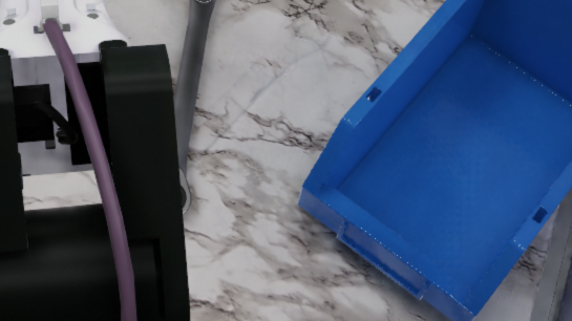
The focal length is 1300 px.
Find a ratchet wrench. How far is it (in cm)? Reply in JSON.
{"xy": [192, 67], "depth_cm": 101.7}
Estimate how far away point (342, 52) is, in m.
1.05
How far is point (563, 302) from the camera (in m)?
1.03
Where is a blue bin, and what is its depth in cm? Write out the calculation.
Location: (381, 180)
Endpoints: (392, 62), (566, 192)
Apparent size = √((566 − 392)² + (192 − 62)²) = 217 px
Real size ≈ 15.2 cm
Depth = focal length × real size ÷ apparent size = 1300 × 15.2 ÷ 217 = 91.1 cm
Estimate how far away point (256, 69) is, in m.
1.03
